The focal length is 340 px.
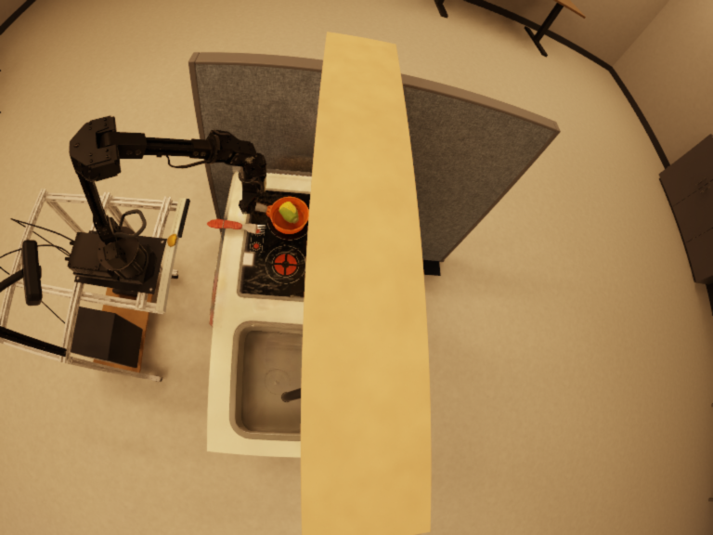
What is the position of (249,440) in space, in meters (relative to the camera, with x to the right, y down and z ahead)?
(-0.216, 0.348, 0.606)

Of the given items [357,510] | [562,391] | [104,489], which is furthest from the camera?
[562,391]

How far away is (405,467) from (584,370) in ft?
6.274

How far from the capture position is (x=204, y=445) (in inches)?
44.41

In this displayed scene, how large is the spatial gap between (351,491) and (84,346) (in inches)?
42.44

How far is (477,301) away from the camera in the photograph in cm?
161.7

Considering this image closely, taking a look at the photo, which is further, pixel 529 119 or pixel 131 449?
pixel 131 449

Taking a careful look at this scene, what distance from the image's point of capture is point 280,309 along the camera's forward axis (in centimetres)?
72.0

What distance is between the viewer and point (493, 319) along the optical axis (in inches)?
63.04

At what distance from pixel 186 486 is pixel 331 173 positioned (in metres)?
1.351

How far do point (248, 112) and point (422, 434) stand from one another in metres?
0.850

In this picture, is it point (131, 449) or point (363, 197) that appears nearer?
point (363, 197)

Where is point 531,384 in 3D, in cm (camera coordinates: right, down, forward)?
(88.9, 59.2, 151.8)

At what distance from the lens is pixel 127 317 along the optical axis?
3.805 ft

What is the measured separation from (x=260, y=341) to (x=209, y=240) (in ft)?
2.842

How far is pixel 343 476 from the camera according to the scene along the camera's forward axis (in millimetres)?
246

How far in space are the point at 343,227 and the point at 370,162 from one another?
0.295 feet

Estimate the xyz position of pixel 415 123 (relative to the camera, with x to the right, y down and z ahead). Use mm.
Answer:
(161, -392, 872)

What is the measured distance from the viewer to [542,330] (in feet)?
5.398

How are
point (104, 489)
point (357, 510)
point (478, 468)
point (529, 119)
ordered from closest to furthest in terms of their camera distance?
point (357, 510) → point (529, 119) → point (104, 489) → point (478, 468)

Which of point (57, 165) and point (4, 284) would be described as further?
point (57, 165)

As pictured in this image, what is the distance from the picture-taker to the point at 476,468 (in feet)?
4.301

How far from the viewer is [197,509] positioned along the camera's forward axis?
3.339ft
